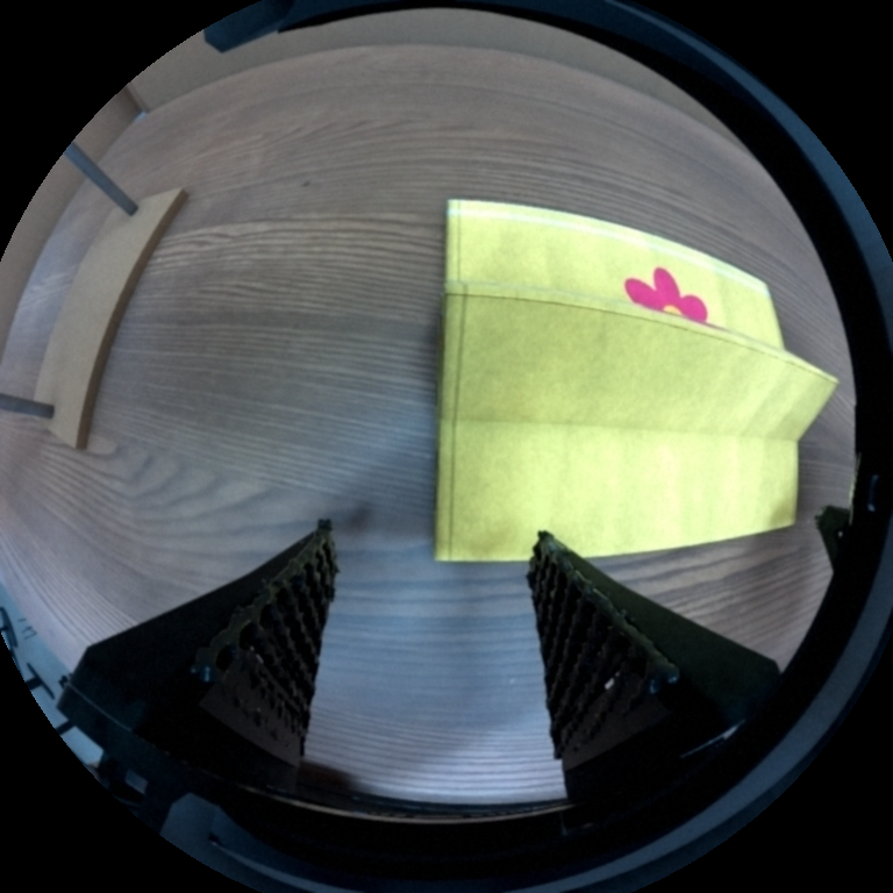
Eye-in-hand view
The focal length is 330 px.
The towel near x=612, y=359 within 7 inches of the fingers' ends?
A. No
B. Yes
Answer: B
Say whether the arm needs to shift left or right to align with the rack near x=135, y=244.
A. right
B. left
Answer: B
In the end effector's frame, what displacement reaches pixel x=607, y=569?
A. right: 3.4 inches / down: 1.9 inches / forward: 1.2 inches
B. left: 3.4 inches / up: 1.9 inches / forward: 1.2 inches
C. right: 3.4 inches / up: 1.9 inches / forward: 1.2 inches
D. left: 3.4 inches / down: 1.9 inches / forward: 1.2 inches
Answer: A
